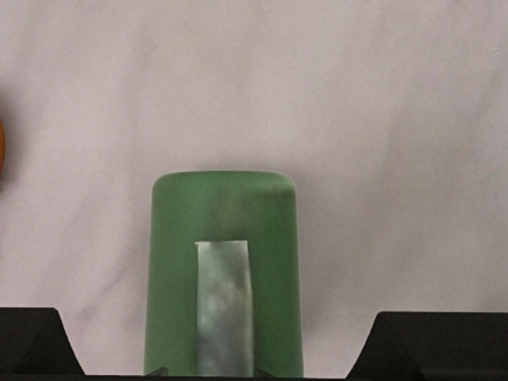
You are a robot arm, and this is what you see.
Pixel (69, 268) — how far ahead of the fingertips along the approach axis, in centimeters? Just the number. 11.0
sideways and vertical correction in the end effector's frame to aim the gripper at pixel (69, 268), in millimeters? 96 to the left and 27 down
